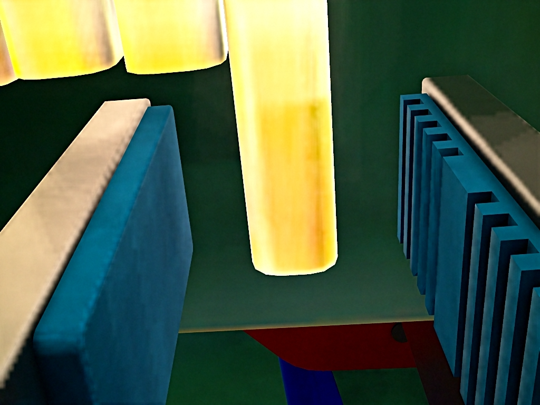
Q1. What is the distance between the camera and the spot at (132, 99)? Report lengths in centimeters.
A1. 7.9

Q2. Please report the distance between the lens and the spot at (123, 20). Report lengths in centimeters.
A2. 7.1

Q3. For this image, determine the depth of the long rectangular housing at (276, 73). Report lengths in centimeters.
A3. 7.2

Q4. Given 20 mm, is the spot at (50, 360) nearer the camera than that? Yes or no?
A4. No

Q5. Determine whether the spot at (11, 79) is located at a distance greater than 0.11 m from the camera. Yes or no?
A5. No

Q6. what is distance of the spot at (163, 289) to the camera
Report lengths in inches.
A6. 2.6

